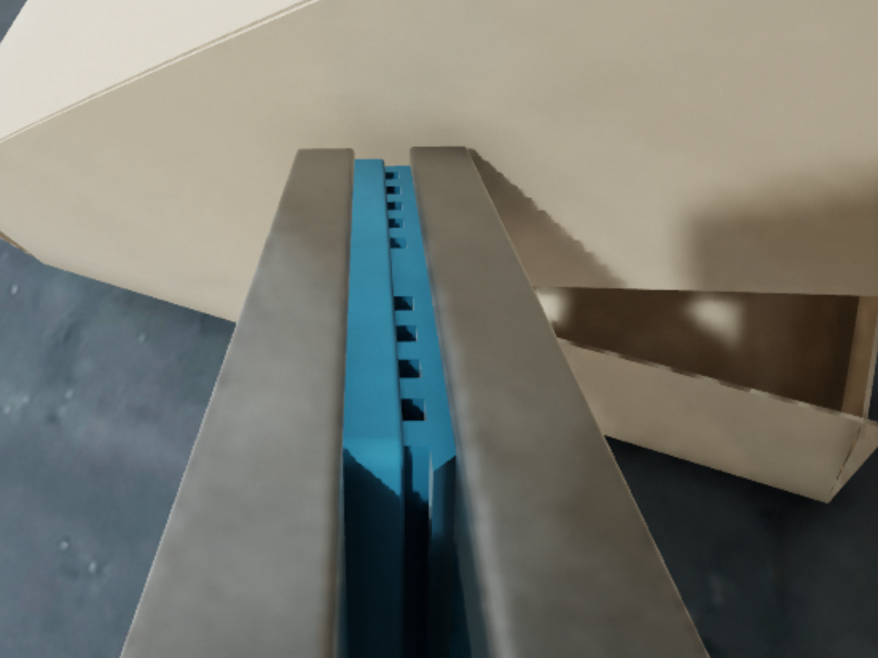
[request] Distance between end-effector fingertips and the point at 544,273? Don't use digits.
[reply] Three centimetres.
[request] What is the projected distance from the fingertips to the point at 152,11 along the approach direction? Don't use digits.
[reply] Three centimetres.
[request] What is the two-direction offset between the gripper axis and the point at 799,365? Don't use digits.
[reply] Right by ten centimetres, then down by seven centimetres.
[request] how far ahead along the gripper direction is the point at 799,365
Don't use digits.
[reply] Nine centimetres.
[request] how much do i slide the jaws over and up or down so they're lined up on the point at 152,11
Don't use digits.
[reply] Left by three centimetres, then up by two centimetres.
